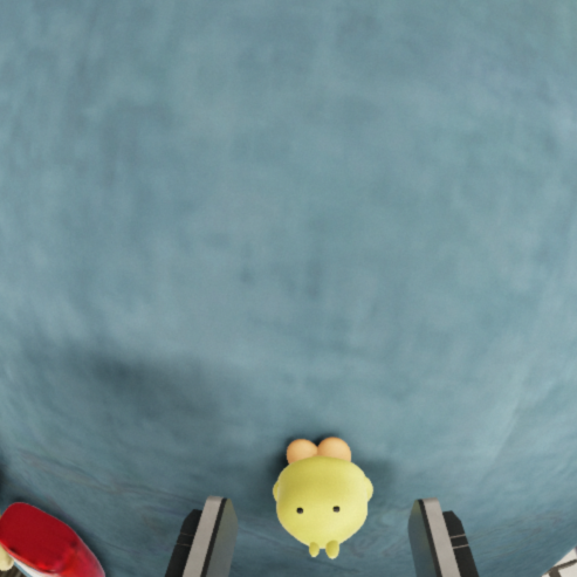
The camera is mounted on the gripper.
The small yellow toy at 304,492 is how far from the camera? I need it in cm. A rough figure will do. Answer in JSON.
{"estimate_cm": 10}
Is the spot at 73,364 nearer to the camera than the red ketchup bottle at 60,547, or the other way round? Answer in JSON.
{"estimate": "spot at 73,364"}
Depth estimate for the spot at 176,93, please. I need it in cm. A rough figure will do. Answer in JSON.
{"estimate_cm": 8}
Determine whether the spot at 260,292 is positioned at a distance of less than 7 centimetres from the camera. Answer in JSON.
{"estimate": false}
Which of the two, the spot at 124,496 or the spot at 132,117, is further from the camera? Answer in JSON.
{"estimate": "spot at 124,496"}
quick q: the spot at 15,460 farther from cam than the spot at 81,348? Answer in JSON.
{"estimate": true}
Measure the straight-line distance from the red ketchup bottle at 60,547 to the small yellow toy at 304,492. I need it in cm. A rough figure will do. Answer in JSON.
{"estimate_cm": 21}
